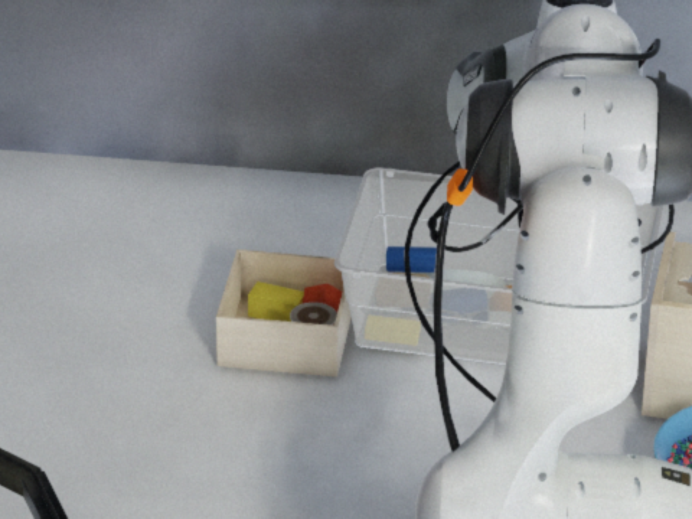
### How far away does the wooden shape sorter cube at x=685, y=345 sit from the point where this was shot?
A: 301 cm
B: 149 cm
A: 301 cm

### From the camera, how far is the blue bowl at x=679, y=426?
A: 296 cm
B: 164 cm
A: 296 cm

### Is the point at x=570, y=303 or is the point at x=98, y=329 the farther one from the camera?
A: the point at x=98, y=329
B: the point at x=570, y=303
A: the point at x=98, y=329

